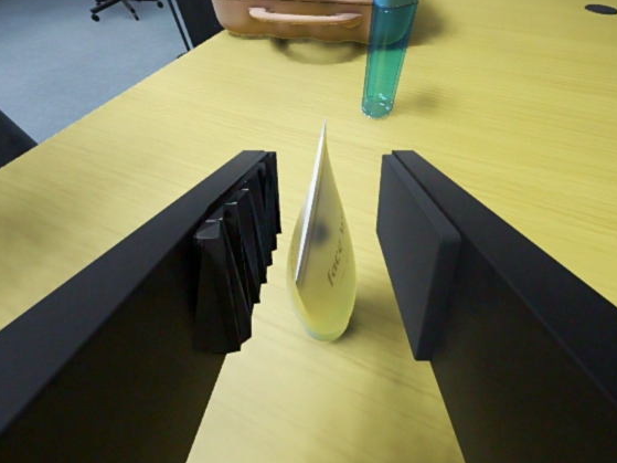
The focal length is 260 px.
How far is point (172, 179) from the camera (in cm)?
23.5
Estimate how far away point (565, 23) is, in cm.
46.9
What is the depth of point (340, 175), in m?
0.24
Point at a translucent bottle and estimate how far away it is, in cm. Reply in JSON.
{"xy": [380, 60], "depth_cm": 24.1}
